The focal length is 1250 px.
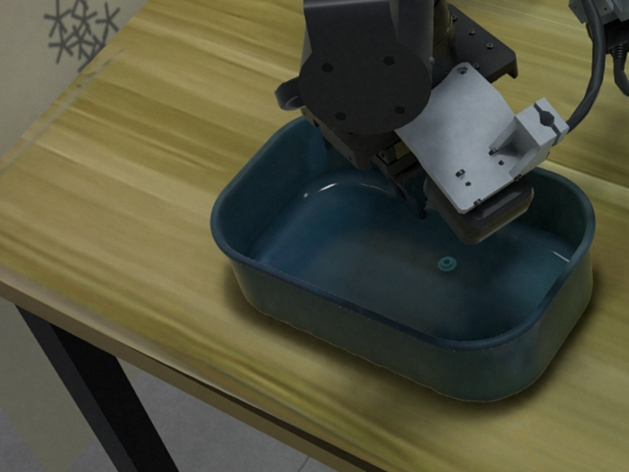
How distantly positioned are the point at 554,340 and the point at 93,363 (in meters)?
0.427

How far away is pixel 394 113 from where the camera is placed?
0.540 m

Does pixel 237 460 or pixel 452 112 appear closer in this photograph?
pixel 452 112

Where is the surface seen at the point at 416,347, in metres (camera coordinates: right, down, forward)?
(0.055, 0.060, 0.679)

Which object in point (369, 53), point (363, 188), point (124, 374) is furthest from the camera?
point (124, 374)

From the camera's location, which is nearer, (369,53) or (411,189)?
(369,53)

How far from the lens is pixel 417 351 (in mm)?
683

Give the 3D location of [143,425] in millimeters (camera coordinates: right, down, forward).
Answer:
(-146, 162, 1069)

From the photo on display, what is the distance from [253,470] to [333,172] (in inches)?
32.77

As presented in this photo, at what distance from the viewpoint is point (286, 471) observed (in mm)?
1576

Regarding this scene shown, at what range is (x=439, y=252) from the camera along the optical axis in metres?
0.776

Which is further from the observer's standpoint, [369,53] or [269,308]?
[269,308]

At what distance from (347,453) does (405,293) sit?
0.373ft

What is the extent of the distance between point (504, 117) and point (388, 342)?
15.3cm

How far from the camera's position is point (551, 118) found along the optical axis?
58.9 cm

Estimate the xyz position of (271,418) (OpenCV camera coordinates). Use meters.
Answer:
(-0.025, 0.105, 0.722)

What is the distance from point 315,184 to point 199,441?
34.27 inches

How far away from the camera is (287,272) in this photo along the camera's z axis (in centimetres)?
79.2

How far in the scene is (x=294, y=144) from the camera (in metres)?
0.805

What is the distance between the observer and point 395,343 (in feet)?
2.267

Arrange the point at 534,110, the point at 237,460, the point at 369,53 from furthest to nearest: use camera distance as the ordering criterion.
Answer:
the point at 237,460 > the point at 534,110 > the point at 369,53

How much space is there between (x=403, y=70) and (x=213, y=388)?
292mm

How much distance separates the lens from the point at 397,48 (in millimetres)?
513
